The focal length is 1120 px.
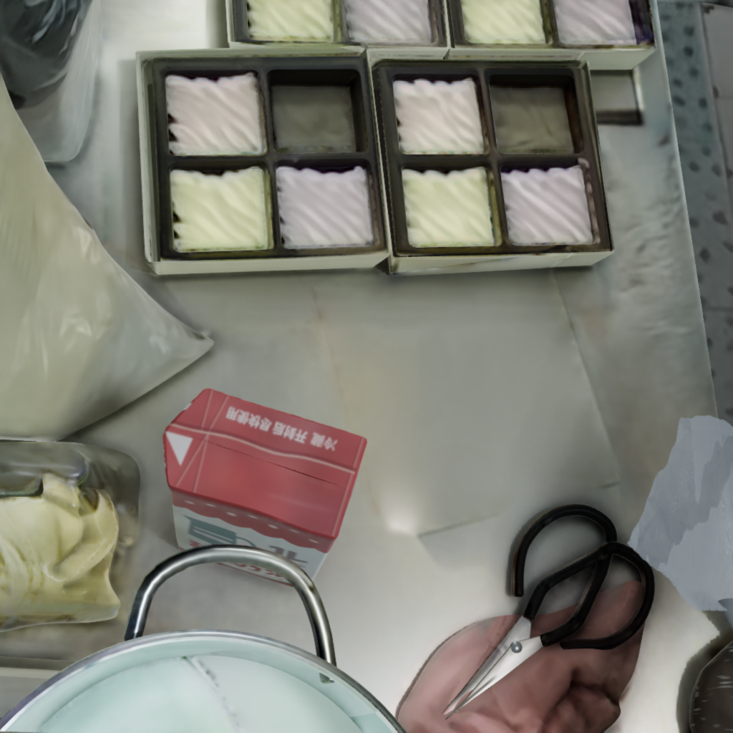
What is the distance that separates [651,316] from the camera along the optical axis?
88.5cm

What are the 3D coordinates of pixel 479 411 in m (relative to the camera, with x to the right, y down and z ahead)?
(0.085, 0.034, 0.840)

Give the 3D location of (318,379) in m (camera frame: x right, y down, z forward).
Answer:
(-0.035, 0.010, 0.830)

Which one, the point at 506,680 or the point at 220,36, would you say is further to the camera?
the point at 220,36

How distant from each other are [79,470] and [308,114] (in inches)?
13.09

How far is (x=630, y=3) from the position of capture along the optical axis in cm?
94.1

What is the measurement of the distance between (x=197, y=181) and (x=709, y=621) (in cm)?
49.5

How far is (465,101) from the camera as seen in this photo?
2.912 ft

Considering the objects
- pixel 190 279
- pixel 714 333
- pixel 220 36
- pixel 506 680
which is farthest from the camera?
pixel 714 333

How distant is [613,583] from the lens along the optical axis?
0.81 meters

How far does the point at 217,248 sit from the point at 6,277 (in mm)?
185

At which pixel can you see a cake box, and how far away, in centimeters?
[442,108], 88.3 centimeters

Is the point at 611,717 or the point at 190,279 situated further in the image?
the point at 190,279

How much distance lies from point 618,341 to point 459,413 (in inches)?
5.65

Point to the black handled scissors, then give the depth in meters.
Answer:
(513, 645), 0.772 meters

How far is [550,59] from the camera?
3.019 feet

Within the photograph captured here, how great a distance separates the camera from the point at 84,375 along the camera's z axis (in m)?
0.76

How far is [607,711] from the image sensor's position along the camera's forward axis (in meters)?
0.77

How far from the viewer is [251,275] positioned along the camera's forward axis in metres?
0.85
